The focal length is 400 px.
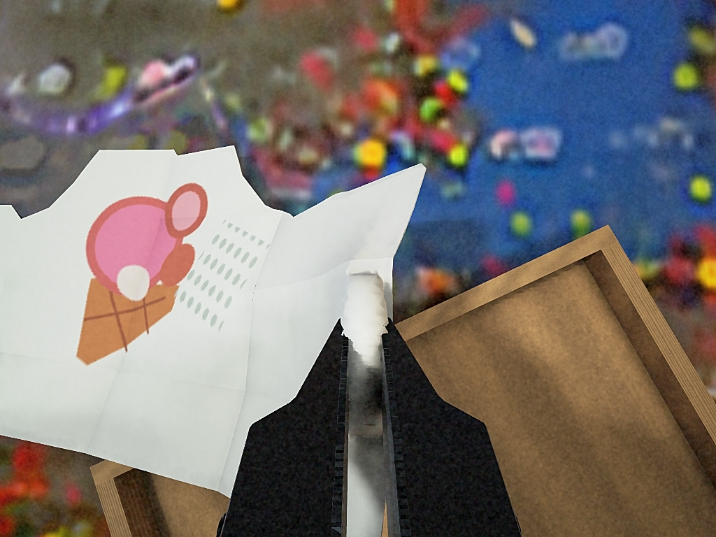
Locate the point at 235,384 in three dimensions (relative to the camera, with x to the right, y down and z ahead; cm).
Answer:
(-4.7, 4.5, 15.4)

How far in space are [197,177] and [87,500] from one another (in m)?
0.16

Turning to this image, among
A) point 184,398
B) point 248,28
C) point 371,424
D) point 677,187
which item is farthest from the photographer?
point 248,28

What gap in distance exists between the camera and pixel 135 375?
0.592 feet

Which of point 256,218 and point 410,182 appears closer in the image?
point 410,182

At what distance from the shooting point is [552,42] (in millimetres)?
209

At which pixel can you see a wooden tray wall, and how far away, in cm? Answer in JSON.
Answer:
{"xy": [540, 269], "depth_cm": 16.7}

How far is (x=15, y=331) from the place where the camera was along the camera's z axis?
20.0 centimetres

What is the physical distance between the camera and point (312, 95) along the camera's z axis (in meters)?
0.21

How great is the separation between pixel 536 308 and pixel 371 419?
130 mm

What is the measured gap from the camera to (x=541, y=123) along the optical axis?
203 mm

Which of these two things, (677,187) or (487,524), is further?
(677,187)

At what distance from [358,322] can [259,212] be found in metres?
0.12

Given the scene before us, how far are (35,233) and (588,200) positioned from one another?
0.28 meters

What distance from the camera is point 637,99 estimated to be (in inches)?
7.93

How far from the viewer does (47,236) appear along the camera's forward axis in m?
0.21

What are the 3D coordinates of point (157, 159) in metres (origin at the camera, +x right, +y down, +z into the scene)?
(-0.107, -0.058, 0.213)

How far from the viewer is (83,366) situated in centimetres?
19.0
